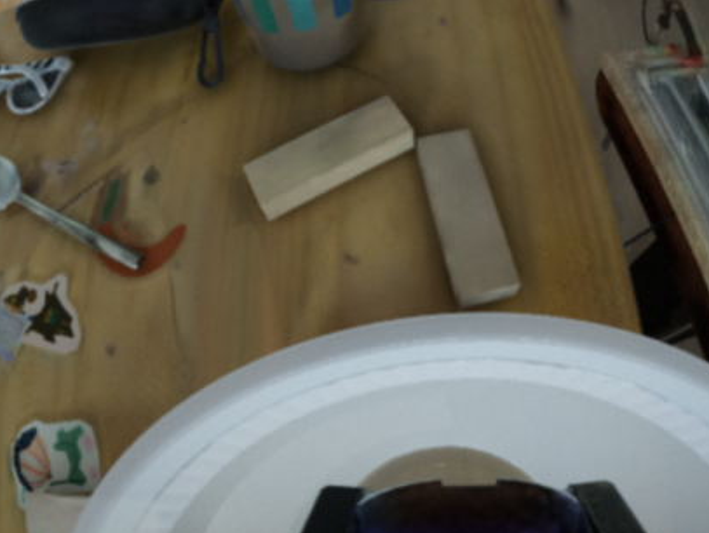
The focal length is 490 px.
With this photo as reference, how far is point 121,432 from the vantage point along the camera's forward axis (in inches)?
7.81

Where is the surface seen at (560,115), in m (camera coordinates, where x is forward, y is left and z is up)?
(0.223, -0.102, 0.075)

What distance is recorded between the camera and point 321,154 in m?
0.215

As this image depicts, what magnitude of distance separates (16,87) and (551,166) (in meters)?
0.359

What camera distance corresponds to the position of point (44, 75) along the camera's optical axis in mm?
289

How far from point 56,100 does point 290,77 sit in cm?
16.9

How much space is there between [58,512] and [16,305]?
0.369 feet

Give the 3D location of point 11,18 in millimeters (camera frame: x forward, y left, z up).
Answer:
(337, 324, 205)

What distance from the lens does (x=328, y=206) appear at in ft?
0.730

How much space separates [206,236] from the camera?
22.6cm

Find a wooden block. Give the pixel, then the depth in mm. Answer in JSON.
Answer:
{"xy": [459, 199], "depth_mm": 198}

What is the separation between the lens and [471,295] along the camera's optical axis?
7.23 inches

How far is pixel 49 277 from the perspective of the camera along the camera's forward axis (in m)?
0.231

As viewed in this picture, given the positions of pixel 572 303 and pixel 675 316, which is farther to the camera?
pixel 675 316

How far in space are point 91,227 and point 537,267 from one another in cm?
22.1

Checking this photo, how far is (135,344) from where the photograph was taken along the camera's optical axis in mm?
212

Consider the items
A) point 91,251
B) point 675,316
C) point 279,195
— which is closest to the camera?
point 279,195

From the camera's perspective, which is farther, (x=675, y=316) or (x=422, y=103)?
(x=675, y=316)
